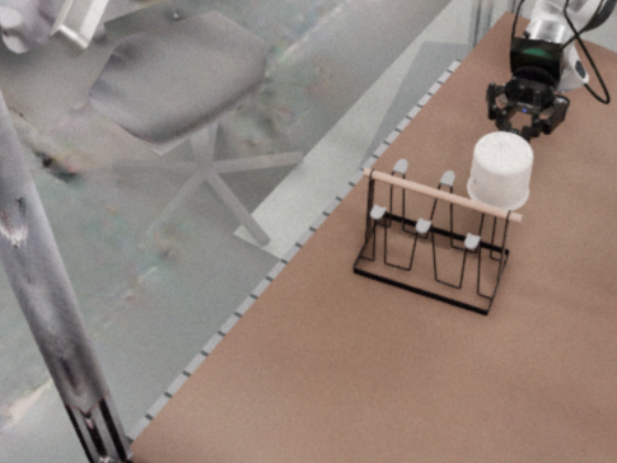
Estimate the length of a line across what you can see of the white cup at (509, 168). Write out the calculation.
Actual size ≈ 8.7 cm
Edges: (472, 161), (530, 173)
Apparent size = √((530 - 472)² + (173 - 161)²) = 59 px
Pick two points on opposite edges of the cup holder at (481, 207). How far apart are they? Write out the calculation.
Actual size ≈ 20.6 cm
Edges: (411, 292), (450, 170)
Apparent size = √((450 - 411)² + (292 - 170)²) = 128 px
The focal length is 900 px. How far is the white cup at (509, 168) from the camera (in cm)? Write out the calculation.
Distance = focal length × actual size / apparent size = 900 × 8.7 / 59 = 132.7 cm
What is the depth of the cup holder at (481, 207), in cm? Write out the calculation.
Distance = focal length × actual size / apparent size = 900 × 20.6 / 128 = 144.8 cm
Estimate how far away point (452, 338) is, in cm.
137.1
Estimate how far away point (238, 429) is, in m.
1.257
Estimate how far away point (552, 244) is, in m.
1.505
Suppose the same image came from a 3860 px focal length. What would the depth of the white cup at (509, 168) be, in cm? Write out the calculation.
Distance = focal length × actual size / apparent size = 3860 × 8.7 / 59 = 569.2 cm
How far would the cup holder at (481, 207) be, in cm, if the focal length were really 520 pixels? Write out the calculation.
Distance = focal length × actual size / apparent size = 520 × 20.6 / 128 = 83.7 cm
